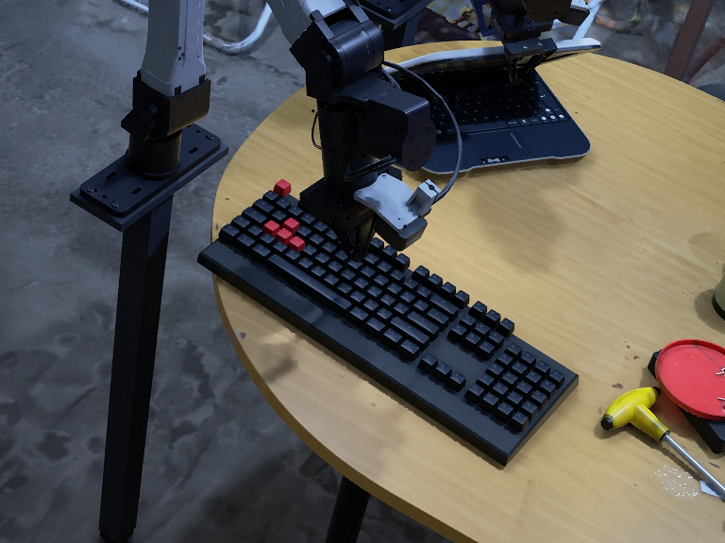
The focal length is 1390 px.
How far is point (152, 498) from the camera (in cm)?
231.2
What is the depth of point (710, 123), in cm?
205.5
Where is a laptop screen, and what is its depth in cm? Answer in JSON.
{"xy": [444, 62], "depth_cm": 176.0}
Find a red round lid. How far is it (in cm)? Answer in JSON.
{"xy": [693, 375], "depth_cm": 162.0}
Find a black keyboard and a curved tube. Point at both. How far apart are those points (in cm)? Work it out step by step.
Black keyboard: at (271, 259), depth: about 162.5 cm
Curved tube: at (267, 11), depth: about 321.6 cm
Offset across the image: about 59.8 cm
Depth offset = 321.6 - 162.5 = 159.1 cm
Total distance = sqrt(offset across the image^2 + depth offset^2) = sqrt(59.8^2 + 159.1^2) = 170.0 cm
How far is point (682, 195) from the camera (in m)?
1.915
